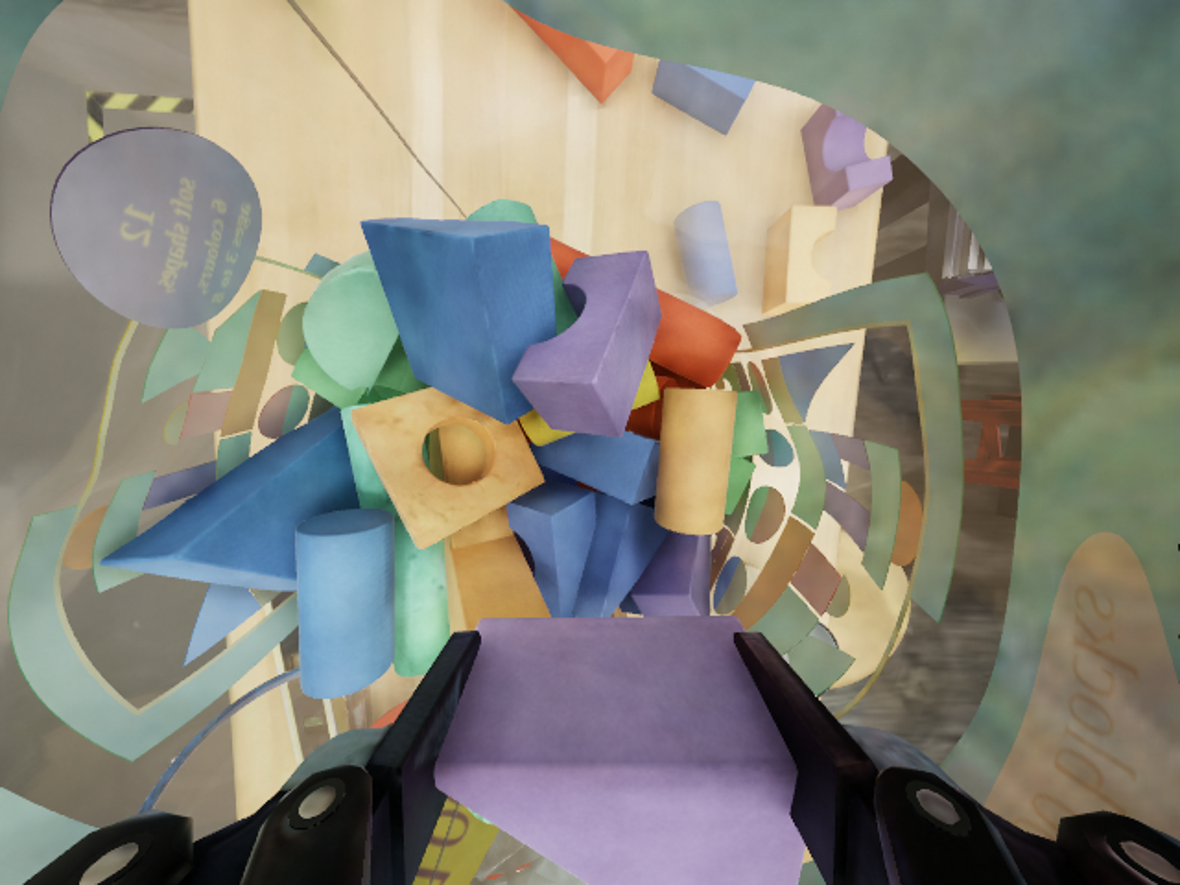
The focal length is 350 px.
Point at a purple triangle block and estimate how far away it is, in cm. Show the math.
Location: (666, 710)
Edges: (441, 750), (788, 750)
Apparent size = 788 − 441 = 347 px
Physical size ≈ 6.6 cm
Distance = focal length × physical size / apparent size = 350 × 6.6 / 347 = 6.7 cm
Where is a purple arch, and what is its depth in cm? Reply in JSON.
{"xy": [585, 365], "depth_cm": 12.8}
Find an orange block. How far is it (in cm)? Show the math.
Location: (410, 482)
Edges: (419, 390), (482, 517)
Apparent size = √((482 − 419)² + (517 − 390)²) = 142 px
Physical size ≈ 7.3 cm
Distance = focal length × physical size / apparent size = 350 × 7.3 / 142 = 18.0 cm
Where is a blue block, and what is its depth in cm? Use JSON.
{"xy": [474, 312], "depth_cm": 12.8}
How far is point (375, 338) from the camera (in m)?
0.175
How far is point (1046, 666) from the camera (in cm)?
8.3
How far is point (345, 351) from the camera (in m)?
0.175
